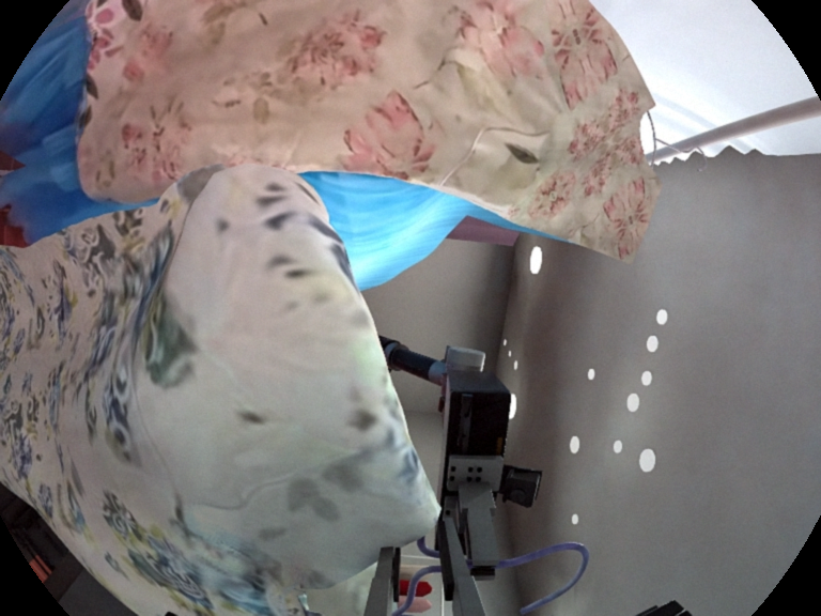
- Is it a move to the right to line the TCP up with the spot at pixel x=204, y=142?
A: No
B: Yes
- A
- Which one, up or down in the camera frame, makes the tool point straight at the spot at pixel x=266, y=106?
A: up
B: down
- A
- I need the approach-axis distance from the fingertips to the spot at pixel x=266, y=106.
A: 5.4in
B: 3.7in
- A
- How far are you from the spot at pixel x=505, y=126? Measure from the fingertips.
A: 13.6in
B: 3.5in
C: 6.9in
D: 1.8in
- A
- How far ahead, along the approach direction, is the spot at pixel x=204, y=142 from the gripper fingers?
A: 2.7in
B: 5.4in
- B
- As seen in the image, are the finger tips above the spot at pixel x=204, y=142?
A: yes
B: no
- B
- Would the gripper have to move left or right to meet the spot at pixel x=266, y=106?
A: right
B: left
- B
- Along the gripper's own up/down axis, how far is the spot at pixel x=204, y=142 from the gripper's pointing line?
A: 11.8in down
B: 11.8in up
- B
